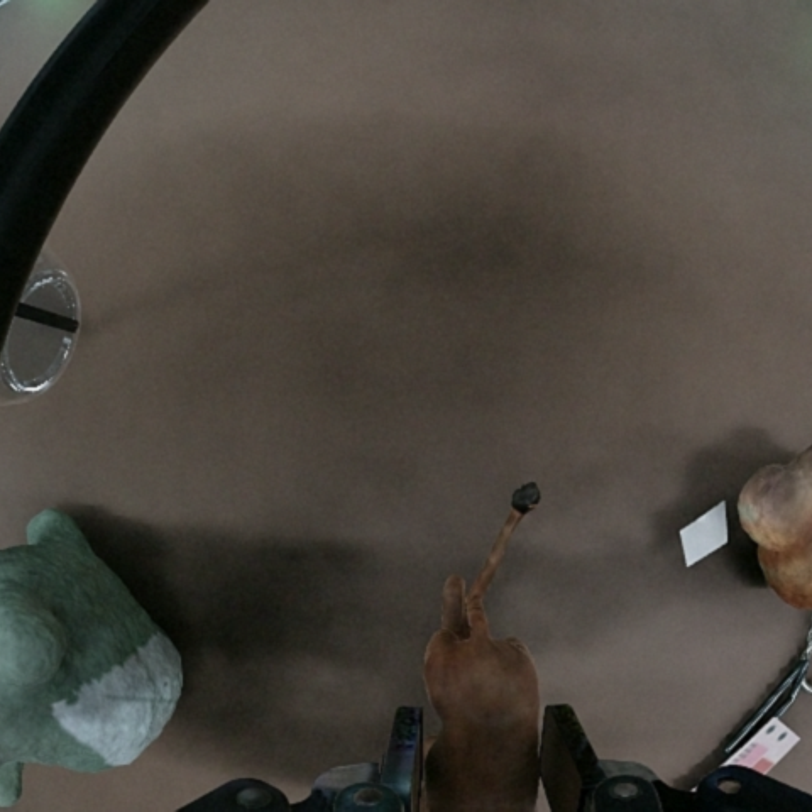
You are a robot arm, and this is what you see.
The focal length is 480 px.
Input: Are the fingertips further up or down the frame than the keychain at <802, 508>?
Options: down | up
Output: down
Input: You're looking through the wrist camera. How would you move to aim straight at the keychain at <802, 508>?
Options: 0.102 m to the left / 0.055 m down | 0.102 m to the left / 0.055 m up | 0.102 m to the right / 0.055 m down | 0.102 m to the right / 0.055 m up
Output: 0.102 m to the right / 0.055 m up
